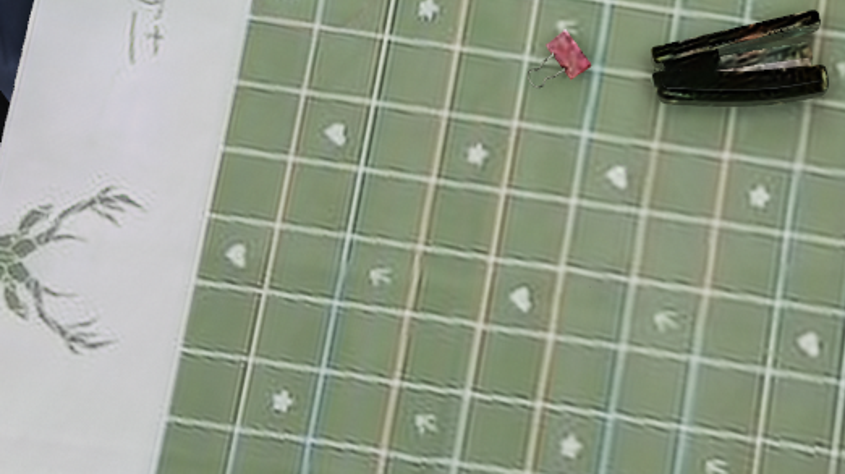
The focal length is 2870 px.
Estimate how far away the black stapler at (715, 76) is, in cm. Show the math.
True size ≈ 11.2 cm
Endpoints: (654, 91), (812, 54)
Size in the image = √((812 - 654)² + (91 - 54)²) = 162 px
Distance from the camera = focal length · true size / size in the image = 2870 · 11.2 / 162 = 198.4 cm
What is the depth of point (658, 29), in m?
2.002
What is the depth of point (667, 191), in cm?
196.7
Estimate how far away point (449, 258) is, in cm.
195.8
